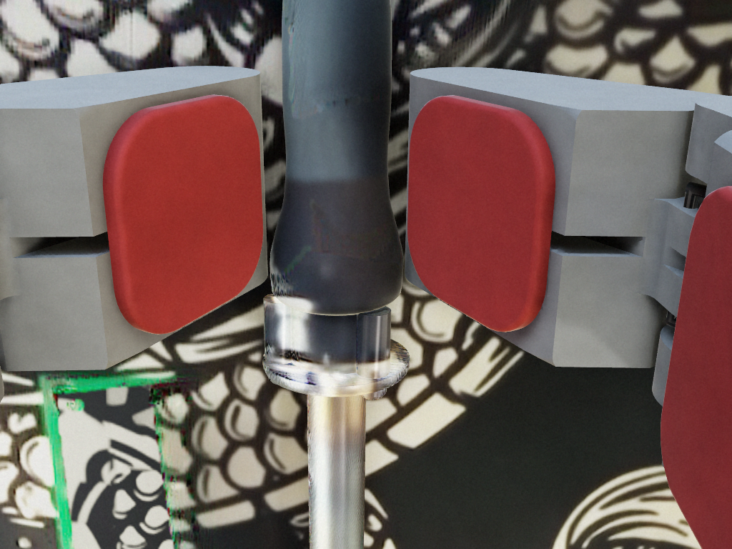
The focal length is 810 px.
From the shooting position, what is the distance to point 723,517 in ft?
0.217

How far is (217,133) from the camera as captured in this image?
11.3cm

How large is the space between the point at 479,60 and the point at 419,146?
0.028m

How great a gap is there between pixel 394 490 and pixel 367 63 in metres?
0.092

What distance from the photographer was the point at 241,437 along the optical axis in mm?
166

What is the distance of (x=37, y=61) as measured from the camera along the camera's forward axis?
5.47 inches

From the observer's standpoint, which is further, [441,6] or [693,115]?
[441,6]

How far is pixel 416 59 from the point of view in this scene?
0.140 m

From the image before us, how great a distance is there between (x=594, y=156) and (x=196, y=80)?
0.058 meters

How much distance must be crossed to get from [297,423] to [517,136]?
0.086 meters

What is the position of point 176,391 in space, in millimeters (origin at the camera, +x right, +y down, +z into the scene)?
(-38, 24, 162)

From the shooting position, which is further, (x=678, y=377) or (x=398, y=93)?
(x=398, y=93)

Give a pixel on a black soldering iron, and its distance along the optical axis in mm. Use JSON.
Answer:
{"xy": [342, 96], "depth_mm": 123}

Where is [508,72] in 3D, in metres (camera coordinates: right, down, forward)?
(0.023, -0.032, 0.130)

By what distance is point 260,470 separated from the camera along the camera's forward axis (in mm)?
169

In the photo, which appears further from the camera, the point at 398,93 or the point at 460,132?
the point at 398,93

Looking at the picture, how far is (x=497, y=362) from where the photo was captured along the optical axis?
0.161m

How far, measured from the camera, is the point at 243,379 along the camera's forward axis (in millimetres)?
161
